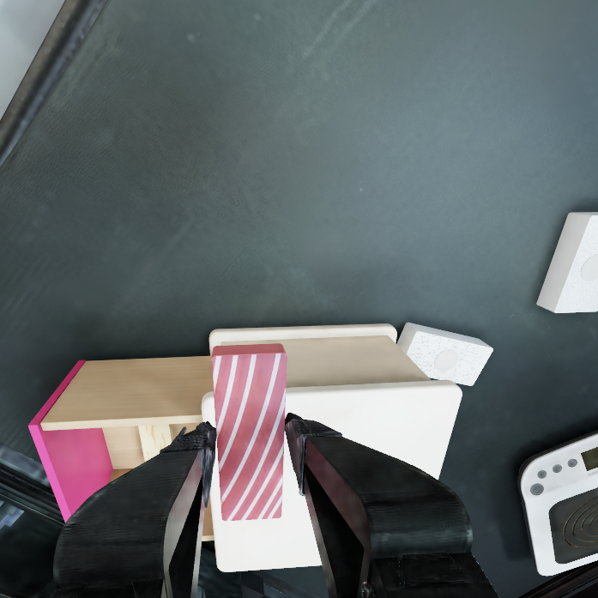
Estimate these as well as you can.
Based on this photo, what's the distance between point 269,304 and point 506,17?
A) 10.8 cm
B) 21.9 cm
B
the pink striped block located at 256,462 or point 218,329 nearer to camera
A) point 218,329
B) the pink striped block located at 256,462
B
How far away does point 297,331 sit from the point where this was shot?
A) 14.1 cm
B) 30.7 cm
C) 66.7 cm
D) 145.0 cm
B
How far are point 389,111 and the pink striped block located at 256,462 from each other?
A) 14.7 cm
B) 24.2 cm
B
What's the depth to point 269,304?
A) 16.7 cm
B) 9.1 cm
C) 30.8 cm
C
